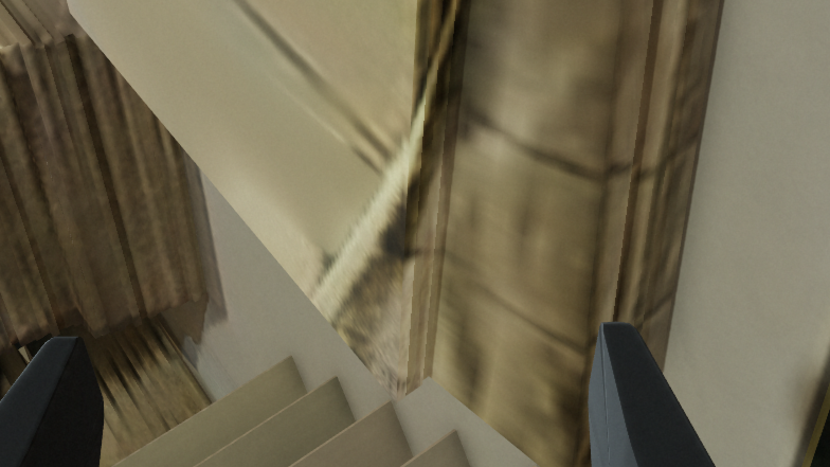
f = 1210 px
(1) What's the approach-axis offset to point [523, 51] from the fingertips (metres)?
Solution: Ignoring sideways offset, point [523, 51] is ahead of the fingertips along the tool axis by 0.096 metres.
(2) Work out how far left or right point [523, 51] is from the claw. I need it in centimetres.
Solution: Measured sideways from the fingers, the position of point [523, 51] is 2.7 centimetres right.
